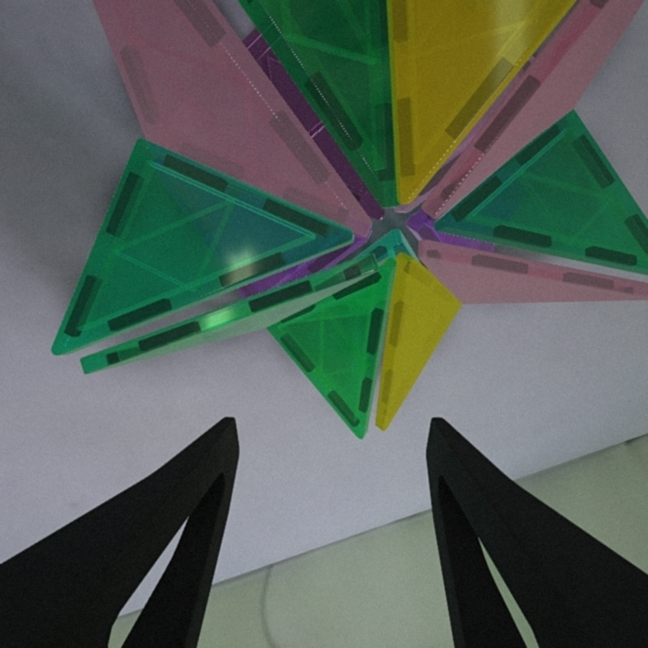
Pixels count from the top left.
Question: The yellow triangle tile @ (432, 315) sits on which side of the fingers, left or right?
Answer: Right

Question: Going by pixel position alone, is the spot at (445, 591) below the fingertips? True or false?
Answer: True

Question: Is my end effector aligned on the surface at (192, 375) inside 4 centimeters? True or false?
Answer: False

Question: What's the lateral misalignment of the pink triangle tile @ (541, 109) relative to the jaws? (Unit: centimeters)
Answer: Right: 5.6 centimeters

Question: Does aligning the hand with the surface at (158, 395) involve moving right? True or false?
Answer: False

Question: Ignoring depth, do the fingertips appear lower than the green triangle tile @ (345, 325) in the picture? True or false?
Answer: True

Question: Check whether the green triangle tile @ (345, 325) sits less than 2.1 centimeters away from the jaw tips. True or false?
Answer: False

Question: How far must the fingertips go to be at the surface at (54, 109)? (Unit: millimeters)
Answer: 123 millimeters

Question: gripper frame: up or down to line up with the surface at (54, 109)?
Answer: Up

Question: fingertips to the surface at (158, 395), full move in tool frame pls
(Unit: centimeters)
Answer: Left: 8.5 centimeters, down: 4.2 centimeters and forward: 6.4 centimeters

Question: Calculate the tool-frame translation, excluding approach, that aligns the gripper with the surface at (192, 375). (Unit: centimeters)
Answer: Left: 6.7 centimeters and down: 3.2 centimeters

